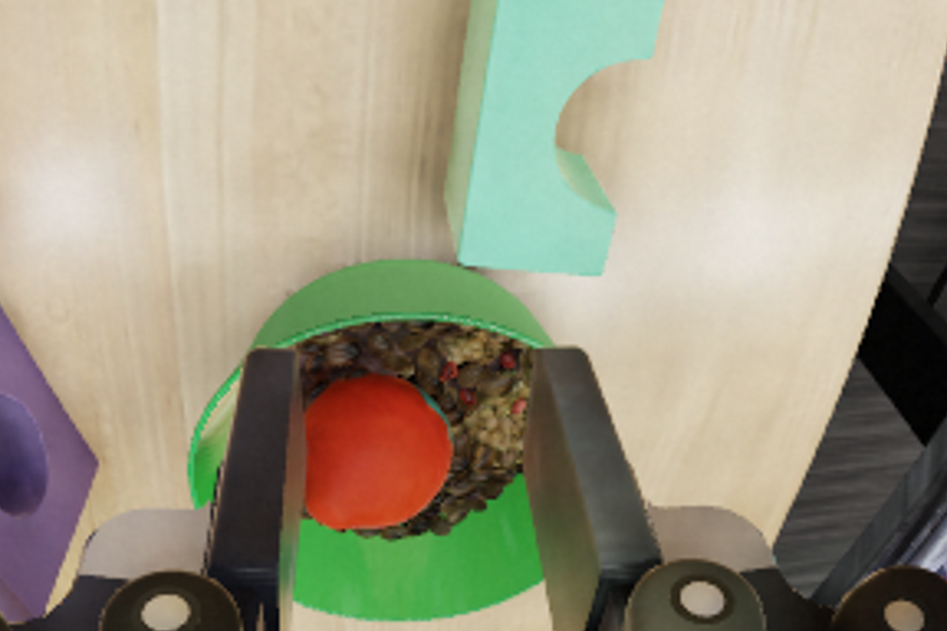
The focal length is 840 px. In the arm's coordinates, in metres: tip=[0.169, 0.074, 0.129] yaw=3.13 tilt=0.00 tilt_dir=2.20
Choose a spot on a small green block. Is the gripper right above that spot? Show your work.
Small green block: at (590, 14)
Going straight down, the gripper lands at: (395, 101)
Error right in the image: about 0.042 m
Error up in the image: about 0.032 m
Image right, in the arm's axes = (cos(yaw), sin(yaw)) = (cos(3.13), sin(3.13)) = (-1.000, 0.012)
Image up, in the arm's axes = (-sin(yaw), cos(yaw)) = (-0.012, -1.000)
Move = error right * image right + error up * image up = 0.042 * (-1.000, 0.012) + 0.032 * (-0.012, -1.000) = (-0.042, -0.031) m
New position = tip + move = (0.169, 0.074) + (-0.042, -0.031) = (0.127, 0.043) m
Length of the move = sqrt((-0.042)^2 + (-0.031)^2) = 0.052 m
Lined up (within 0.02 m)? 0.052 >= 0.02, so no
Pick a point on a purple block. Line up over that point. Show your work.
Purple block: at (11, 501)
Going straight down, the gripper lands at: (395, 101)
Error right in the image: about -0.125 m
Error up in the image: about -0.120 m
Image right, in the arm's axes = (cos(yaw), sin(yaw)) = (cos(3.13), sin(3.13)) = (-1.000, 0.012)
Image up, in the arm's axes = (-sin(yaw), cos(yaw)) = (-0.012, -1.000)
Move = error right * image right + error up * image up = -0.125 * (-1.000, 0.012) + (-0.120) * (-0.012, -1.000) = (0.126, 0.118) m
New position = tip + move = (0.169, 0.074) + (0.126, 0.118) = (0.295, 0.192) m
Length of the move = sqrt(0.126^2 + 0.118^2) = 0.173 m
Lined up before the move (within 0.02 m)? 0.173 >= 0.02, so no
